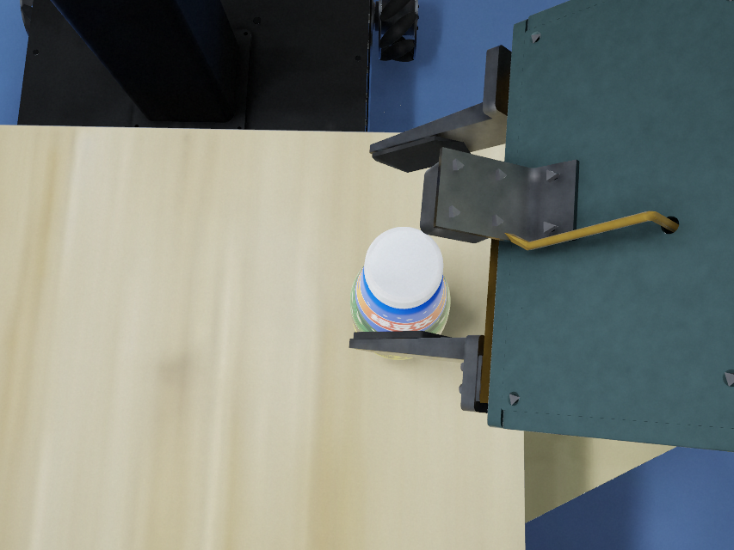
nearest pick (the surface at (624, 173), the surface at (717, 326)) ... The surface at (717, 326).
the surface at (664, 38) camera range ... 22.2 cm.
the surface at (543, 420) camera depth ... 22.5 cm.
